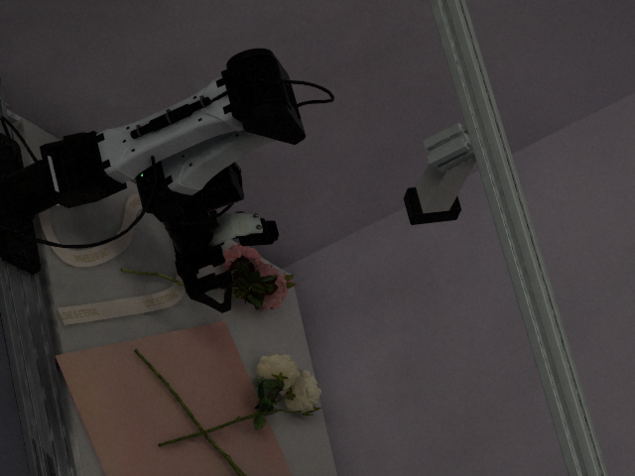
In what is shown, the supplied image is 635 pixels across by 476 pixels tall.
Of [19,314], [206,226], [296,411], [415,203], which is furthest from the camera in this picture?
[296,411]

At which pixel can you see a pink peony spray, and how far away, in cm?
(257,292), 378.1 cm

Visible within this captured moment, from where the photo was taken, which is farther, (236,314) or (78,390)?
(236,314)

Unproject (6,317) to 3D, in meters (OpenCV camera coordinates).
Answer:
(-0.398, 0.102, 3.214)

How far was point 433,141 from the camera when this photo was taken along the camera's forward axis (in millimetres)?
2646

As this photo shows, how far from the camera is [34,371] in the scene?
321.0 centimetres

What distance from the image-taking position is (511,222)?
2.60 metres

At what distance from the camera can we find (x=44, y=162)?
329.5 cm

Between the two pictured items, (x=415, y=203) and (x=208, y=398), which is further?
(x=208, y=398)

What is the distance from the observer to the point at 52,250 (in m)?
3.41

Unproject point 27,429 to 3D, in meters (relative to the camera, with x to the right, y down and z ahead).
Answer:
(-0.363, 0.240, 3.140)

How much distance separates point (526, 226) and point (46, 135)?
1.14m

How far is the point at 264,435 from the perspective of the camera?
371.7 centimetres

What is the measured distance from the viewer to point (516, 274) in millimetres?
2565

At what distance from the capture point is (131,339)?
11.476 ft

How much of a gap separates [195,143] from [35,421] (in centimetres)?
41.8

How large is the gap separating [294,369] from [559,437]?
132.7 cm

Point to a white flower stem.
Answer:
[278,377]

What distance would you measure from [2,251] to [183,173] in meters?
0.26
